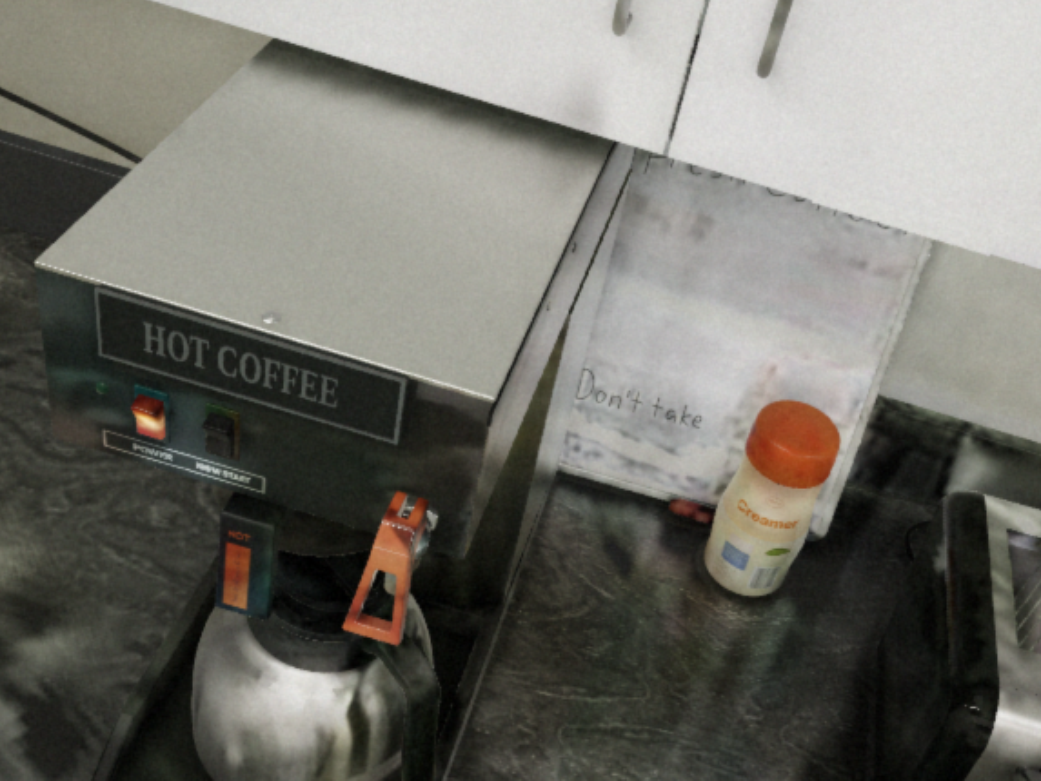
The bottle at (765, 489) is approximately 2.9 inches in width.
